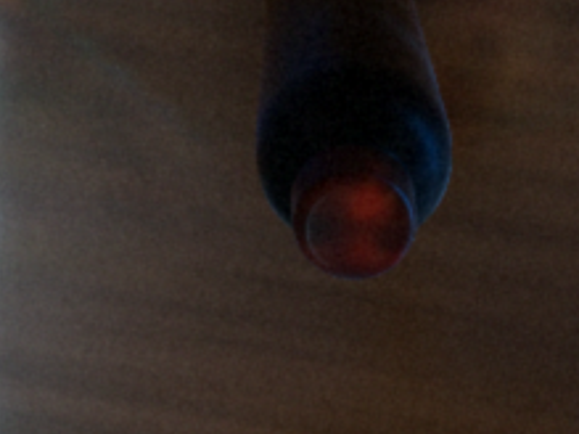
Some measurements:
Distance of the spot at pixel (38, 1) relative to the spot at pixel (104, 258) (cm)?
3.4
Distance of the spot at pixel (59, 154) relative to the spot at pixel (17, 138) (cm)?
0.5
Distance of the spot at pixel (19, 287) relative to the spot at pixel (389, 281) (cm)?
4.8
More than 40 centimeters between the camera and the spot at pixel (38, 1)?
No.
